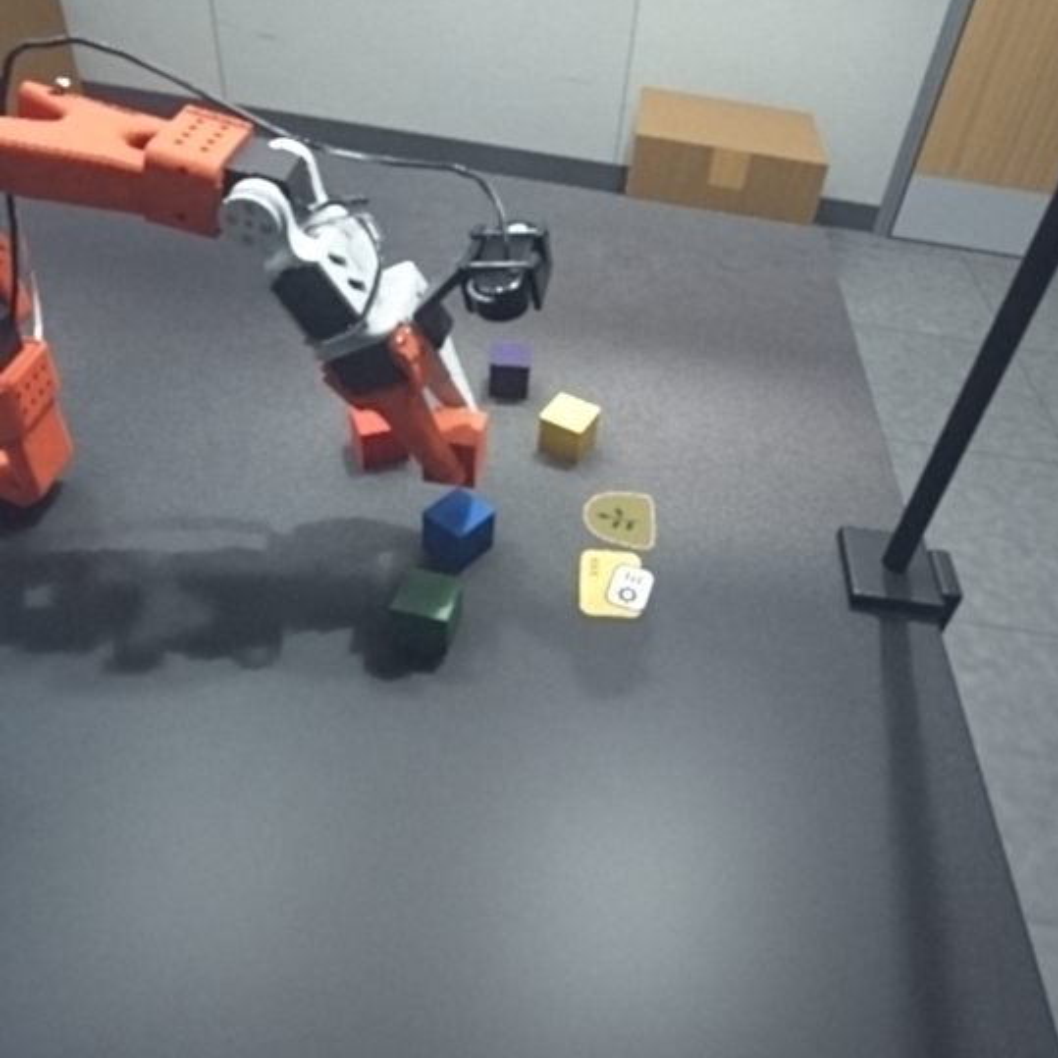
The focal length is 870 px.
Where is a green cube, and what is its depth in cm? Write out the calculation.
Location: (417, 603)
Opposite edges: (418, 649), (435, 573)
Span in the image = √((435 − 418)² + (649 − 573)²) = 78 px
True span ≈ 3.9 cm
Distance from the camera = focal length × true span ÷ span in the image = 870 × 3.9 ÷ 78 = 43.5 cm
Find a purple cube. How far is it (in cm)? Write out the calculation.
Location: (517, 362)
Opposite edges: (507, 398), (511, 343)
Span in the image = √((511 − 507)² + (398 − 343)²) = 55 px
True span ≈ 3.9 cm
Distance from the camera = focal length × true span ÷ span in the image = 870 × 3.9 ÷ 55 = 61.7 cm
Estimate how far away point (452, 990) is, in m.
0.330
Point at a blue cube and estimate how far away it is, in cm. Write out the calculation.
Location: (458, 513)
Opposite edges: (427, 508), (488, 549)
Span in the image = √((488 − 427)² + (549 − 508)²) = 73 px
True span ≈ 4.4 cm
Distance from the camera = focal length × true span ÷ span in the image = 870 × 4.4 ÷ 73 = 52.4 cm
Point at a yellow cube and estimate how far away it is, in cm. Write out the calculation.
Location: (562, 430)
Opposite edges: (556, 457), (578, 400)
Span in the image = √((578 − 556)² + (457 − 400)²) = 61 px
True span ≈ 4.1 cm
Distance from the camera = focal length × true span ÷ span in the image = 870 × 4.1 ÷ 61 = 58.5 cm
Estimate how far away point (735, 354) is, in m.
0.712
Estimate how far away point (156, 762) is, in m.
0.382
